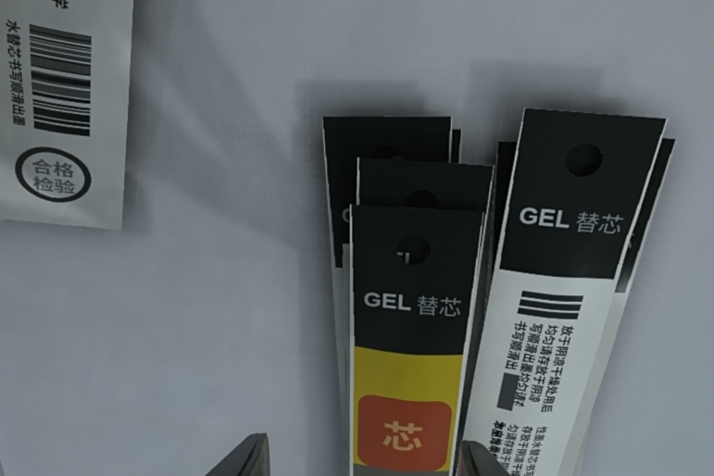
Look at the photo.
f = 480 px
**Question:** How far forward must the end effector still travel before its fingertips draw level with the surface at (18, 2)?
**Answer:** 0.6 inches

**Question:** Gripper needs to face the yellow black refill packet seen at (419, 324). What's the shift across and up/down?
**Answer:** 0.5 inches right and 0.7 inches up

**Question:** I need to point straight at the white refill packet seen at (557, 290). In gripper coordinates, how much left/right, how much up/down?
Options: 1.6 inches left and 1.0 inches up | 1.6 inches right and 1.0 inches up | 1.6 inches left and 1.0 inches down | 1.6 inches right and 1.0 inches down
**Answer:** 1.6 inches right and 1.0 inches up

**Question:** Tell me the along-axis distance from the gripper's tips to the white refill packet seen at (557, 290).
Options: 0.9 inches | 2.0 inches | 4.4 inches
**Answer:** 0.9 inches

